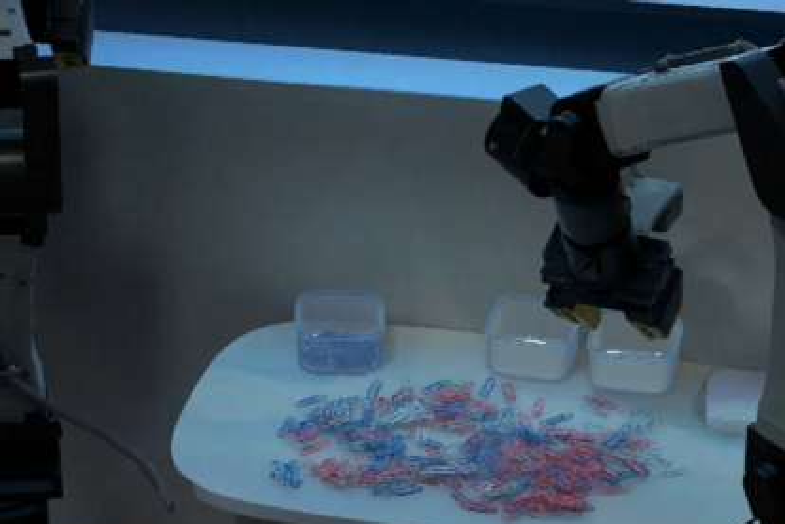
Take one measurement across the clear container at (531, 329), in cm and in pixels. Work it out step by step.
Physical size ≈ 8.2 cm
Edge pixels: (483, 332), (577, 343)
Size in the image = √((577 - 483)² + (343 - 332)²) = 95 px
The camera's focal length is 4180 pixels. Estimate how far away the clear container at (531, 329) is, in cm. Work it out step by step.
Depth = focal length × physical size / size in the image = 4180 × 8.2 / 95 = 360.8 cm
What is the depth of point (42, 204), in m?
2.987
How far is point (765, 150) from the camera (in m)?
3.019
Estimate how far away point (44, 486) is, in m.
3.183
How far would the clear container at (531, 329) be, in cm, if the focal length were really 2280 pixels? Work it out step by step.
Depth = focal length × physical size / size in the image = 2280 × 8.2 / 95 = 196.8 cm
